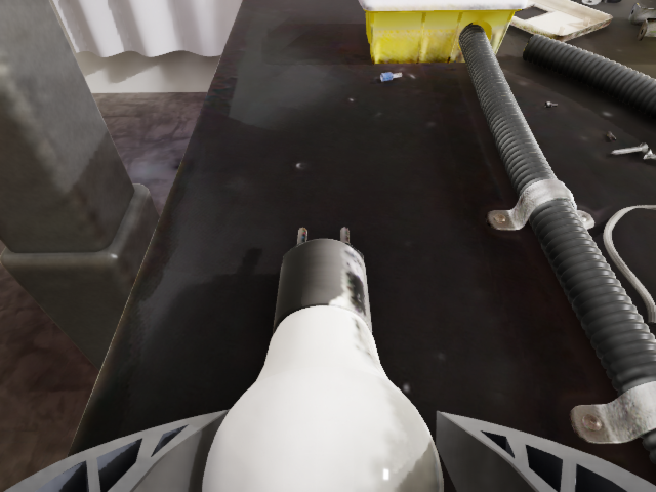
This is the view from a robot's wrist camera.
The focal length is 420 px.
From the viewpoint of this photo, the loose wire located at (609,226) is 20.5 centimeters away.
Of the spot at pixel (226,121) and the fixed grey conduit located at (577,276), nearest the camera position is the fixed grey conduit located at (577,276).
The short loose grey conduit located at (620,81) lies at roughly 28.1 centimeters from the camera.
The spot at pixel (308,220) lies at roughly 21.7 centimeters from the camera.
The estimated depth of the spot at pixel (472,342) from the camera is 17.0 centimeters.
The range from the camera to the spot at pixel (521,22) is 36.6 centimeters.
